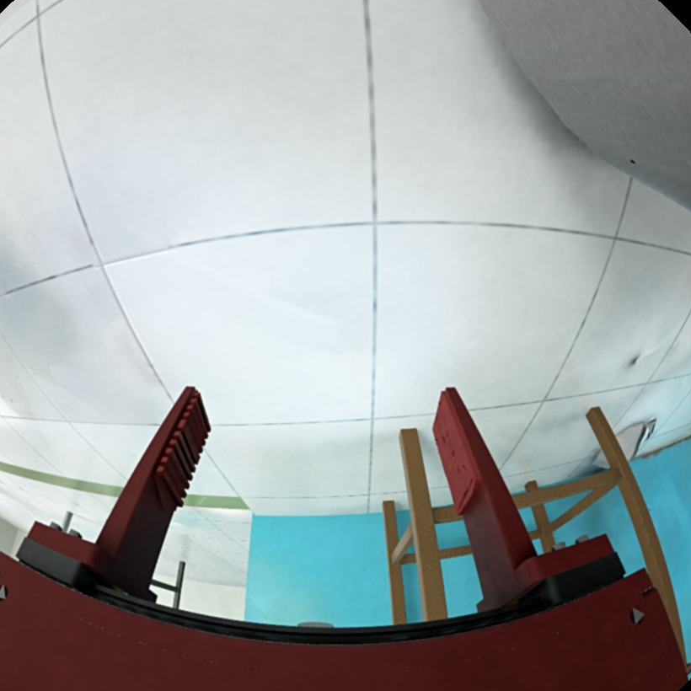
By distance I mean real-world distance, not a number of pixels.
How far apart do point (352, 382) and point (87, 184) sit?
52.9cm

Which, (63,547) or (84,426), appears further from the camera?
(84,426)

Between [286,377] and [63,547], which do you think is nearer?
[63,547]

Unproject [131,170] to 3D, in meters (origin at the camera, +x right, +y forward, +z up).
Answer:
(-0.264, 0.311, 0.221)

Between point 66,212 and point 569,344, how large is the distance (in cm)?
87.8

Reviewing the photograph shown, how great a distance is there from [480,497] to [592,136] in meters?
0.342

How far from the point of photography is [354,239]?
0.404 m

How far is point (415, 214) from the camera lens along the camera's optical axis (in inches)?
15.07

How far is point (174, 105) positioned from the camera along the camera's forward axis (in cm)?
26.9

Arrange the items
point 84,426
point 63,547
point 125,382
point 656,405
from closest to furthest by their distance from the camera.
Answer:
point 63,547
point 125,382
point 84,426
point 656,405

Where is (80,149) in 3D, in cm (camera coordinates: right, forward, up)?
(-33.7, 27.4, 25.7)

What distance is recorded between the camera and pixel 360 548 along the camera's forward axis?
0.941 m

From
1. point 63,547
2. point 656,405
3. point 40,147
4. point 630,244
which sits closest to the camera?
point 63,547

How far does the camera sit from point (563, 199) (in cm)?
35.9

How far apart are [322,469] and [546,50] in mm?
874

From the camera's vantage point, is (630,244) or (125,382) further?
(125,382)

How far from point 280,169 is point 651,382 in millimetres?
1050

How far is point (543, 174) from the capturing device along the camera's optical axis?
0.339m

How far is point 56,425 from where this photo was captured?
670 millimetres

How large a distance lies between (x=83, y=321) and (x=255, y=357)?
330 mm

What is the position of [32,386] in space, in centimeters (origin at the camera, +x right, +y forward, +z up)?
(-78.3, 55.9, -9.5)

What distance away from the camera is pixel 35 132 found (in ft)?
0.775

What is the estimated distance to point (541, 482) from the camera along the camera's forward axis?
100.9cm
